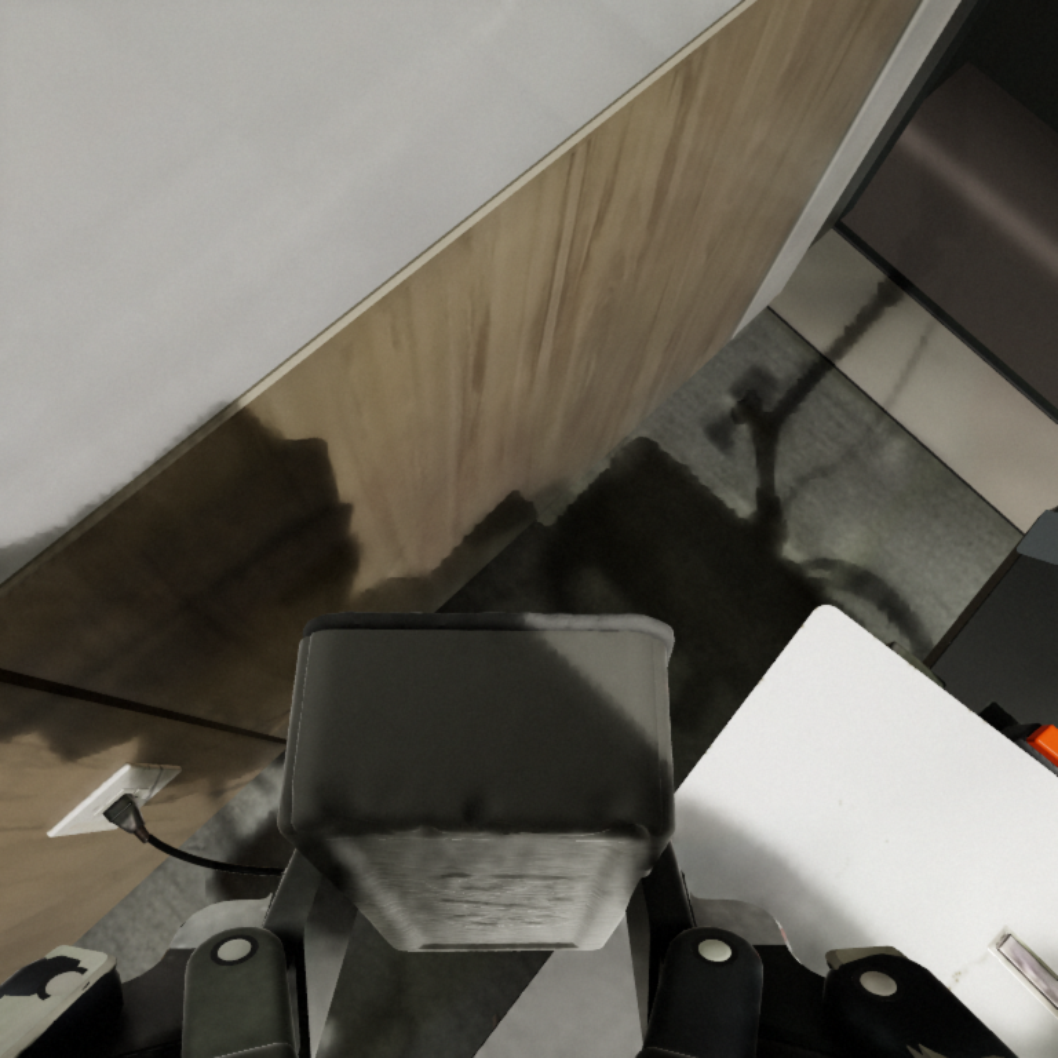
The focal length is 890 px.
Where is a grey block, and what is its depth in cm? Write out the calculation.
Pixel: (482, 799)
Edges: (282, 781), (673, 781)
Size in the image = 673 - 282 = 391 px
Physical size: about 4.8 cm
Depth = focal length * physical size / size in the image = 890 * 4.8 / 391 = 10.9 cm
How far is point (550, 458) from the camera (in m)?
1.127
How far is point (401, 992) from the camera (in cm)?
119.4
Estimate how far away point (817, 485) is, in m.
1.432
